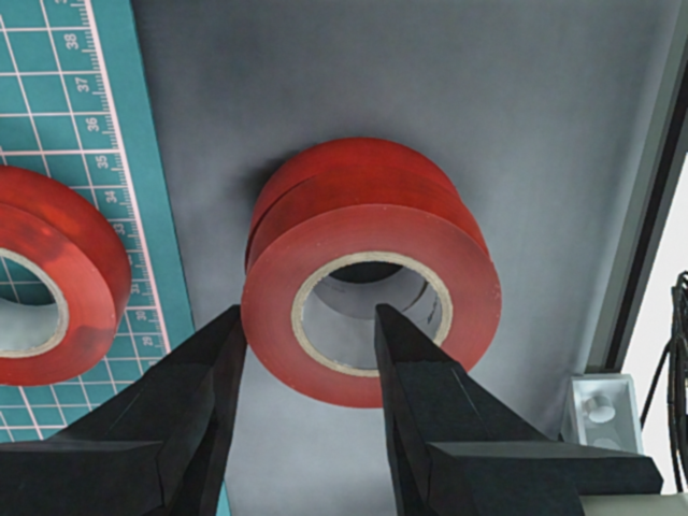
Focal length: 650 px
1. Please identify which of the point at (684, 91) and the red tape roll seen at (339, 233) is nearest the camera.
(A) the point at (684, 91) (B) the red tape roll seen at (339, 233)
(B) the red tape roll seen at (339, 233)
2. Does the camera see the point at (387, 492) from a shorter distance than the point at (259, 269)?
(A) Yes (B) No
(B) No
3. What's the distance to the point at (528, 63) from the camera position?
(A) 29 millimetres (B) 89 millimetres (C) 51 millimetres (D) 155 millimetres
(D) 155 millimetres
4. How long would a straight line from the red tape roll seen at (339, 233) to the point at (387, 492) be?
(A) 236 millimetres (B) 144 millimetres (C) 387 millimetres
(B) 144 millimetres
5. How far does the point at (32, 240) lie from the point of view of this shot?
(A) 156 millimetres (B) 267 millimetres (C) 456 millimetres
(A) 156 millimetres
6. what depth is the point at (200, 313) at
(A) 117 millimetres (B) 196 millimetres
(B) 196 millimetres
7. how far the point at (684, 91) from the point at (502, 206)
(A) 11 millimetres (B) 112 millimetres (C) 52 millimetres (D) 24 millimetres
(C) 52 millimetres
